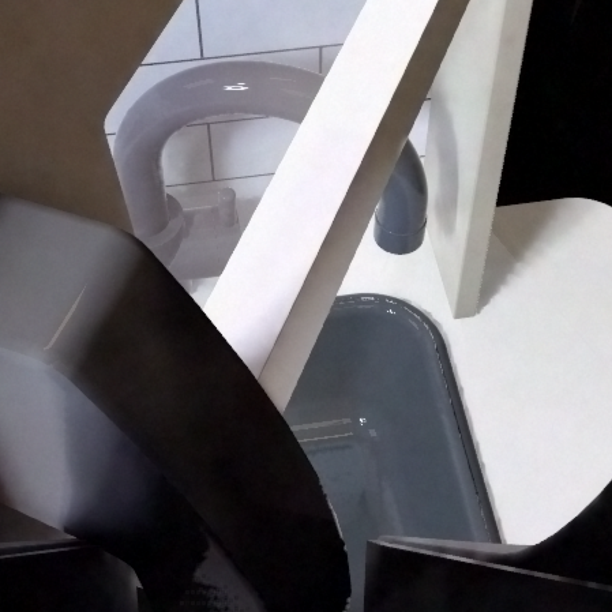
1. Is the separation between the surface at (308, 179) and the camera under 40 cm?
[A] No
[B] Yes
B
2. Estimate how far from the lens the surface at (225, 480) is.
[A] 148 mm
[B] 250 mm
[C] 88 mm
C
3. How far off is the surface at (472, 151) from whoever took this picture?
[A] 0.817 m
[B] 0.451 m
B
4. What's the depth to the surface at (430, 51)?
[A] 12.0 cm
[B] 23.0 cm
B
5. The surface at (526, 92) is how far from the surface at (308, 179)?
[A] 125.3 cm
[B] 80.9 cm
A
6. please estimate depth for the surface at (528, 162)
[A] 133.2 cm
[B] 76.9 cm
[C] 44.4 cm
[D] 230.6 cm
A
